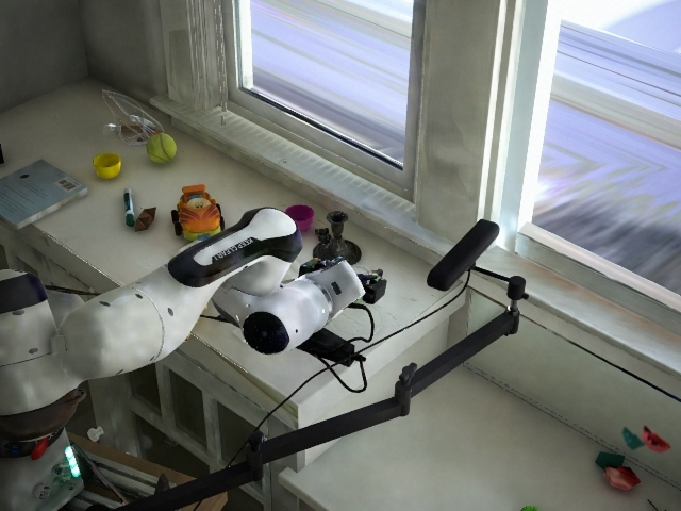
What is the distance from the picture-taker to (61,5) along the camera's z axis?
249.7 cm

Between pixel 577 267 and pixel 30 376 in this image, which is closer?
pixel 30 376

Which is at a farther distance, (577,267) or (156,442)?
(156,442)

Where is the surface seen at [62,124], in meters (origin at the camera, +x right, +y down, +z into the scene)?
(-0.633, -0.299, 2.457)

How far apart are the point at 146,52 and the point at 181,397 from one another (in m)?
0.812

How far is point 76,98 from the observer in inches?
100.39

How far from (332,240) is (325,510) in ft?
1.663

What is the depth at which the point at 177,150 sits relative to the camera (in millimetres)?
2372

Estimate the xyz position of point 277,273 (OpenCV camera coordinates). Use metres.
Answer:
(-0.094, 0.026, 1.598)

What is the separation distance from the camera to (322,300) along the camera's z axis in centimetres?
165.0

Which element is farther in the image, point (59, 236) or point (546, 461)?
point (59, 236)

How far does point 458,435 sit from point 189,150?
0.872 metres

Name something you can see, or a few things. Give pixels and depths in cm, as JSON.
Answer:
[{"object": "dark metal candle holder", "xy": [332, 246], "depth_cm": 205.5}, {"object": "book", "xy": [49, 193], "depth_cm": 220.9}, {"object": "red gem", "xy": [628, 478], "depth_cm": 189.1}, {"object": "orange toy car", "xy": [199, 211], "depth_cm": 209.0}, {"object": "yellow-green ball", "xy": [160, 149], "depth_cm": 228.9}, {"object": "clear plastic bag", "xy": [131, 117], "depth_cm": 232.6}]

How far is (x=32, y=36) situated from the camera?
247.2cm

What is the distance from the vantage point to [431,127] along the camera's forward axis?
1.898 metres

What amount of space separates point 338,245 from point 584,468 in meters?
0.608

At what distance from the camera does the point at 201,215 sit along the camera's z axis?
208.7cm

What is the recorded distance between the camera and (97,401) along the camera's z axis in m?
2.373
